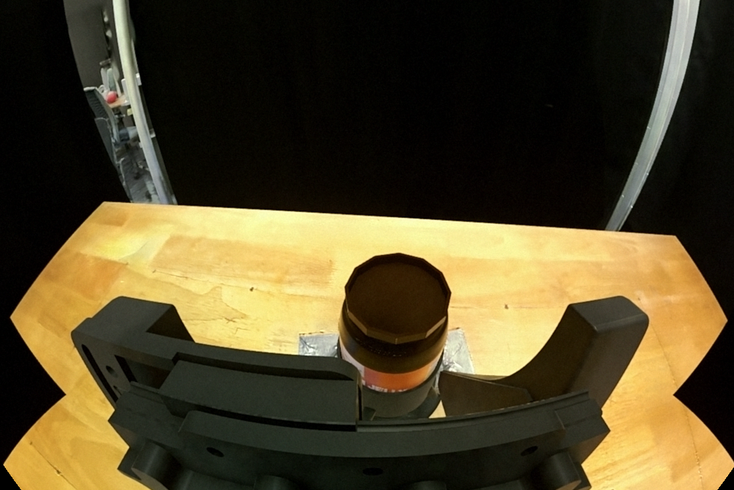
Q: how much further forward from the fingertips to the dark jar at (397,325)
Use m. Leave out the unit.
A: 0.02
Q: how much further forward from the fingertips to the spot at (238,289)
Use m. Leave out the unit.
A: 0.17
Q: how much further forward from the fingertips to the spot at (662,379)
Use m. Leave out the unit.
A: 0.02
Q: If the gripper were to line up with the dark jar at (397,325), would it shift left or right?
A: right
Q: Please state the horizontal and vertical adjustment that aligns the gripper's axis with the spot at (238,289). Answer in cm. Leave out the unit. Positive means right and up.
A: (-15, -5)
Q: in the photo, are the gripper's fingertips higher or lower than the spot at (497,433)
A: higher
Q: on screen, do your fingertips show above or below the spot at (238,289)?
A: below
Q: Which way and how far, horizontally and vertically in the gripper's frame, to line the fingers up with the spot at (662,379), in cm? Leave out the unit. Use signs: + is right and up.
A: (+34, -11)
